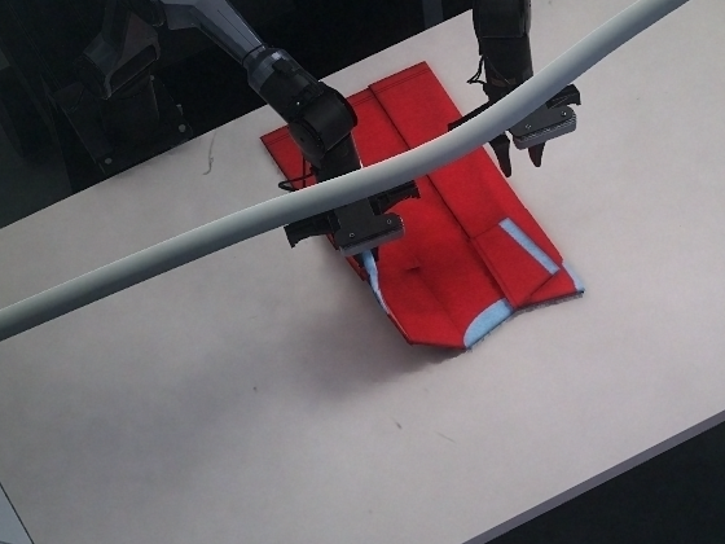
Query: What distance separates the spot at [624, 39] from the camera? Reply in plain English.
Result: It's about 2.83 m away.
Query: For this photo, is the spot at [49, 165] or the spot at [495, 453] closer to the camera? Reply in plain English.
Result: the spot at [495, 453]
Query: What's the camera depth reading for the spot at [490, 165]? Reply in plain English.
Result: The camera is 3.99 m from the spot at [490, 165].
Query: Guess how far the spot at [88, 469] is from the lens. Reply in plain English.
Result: I'd say 3.79 m.
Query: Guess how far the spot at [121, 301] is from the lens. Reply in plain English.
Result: Roughly 3.93 m.
